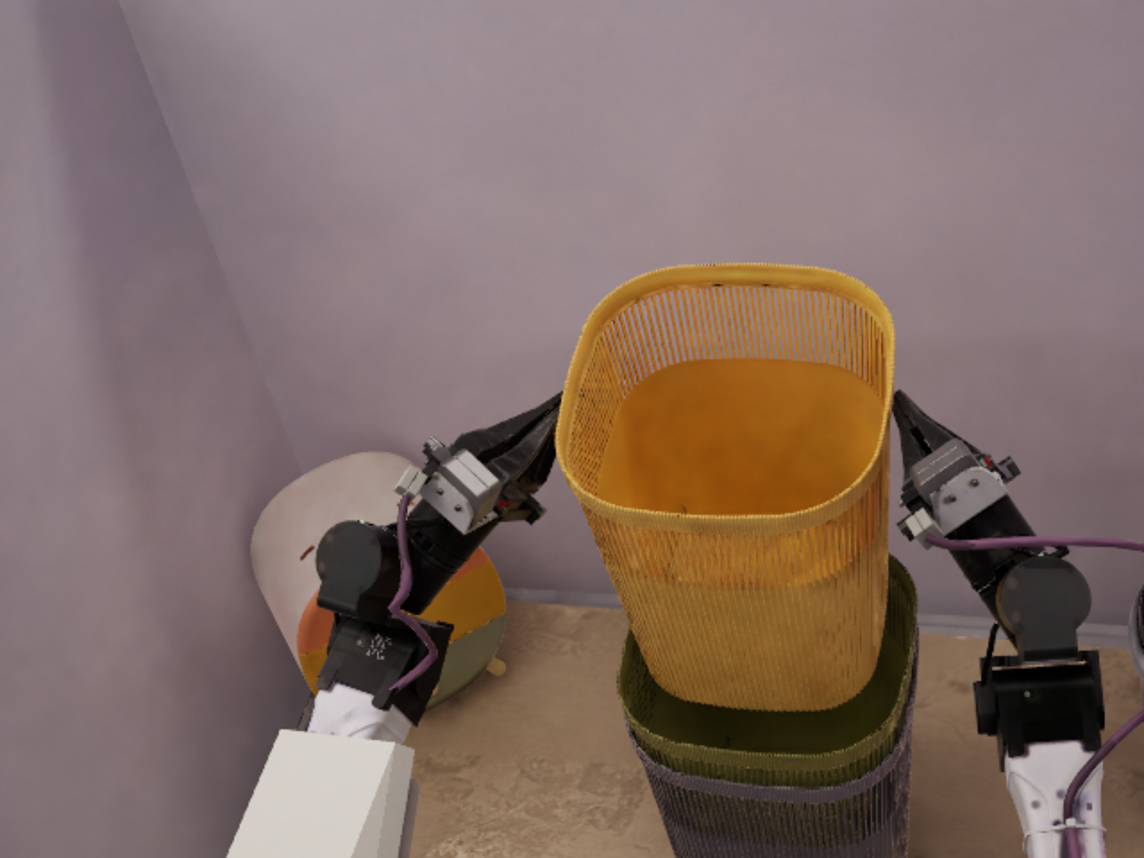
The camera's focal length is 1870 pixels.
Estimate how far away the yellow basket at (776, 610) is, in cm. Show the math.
Physical size ≈ 36.5 cm
Edge pixels: (715, 705), (730, 262)
Apparent size = √((730 - 715)² + (705 - 262)²) = 443 px
Depth = focal length · physical size / apparent size = 1870 · 36.5 / 443 = 154.1 cm
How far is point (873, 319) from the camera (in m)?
1.437
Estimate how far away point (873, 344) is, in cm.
145.7
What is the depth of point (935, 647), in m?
2.011
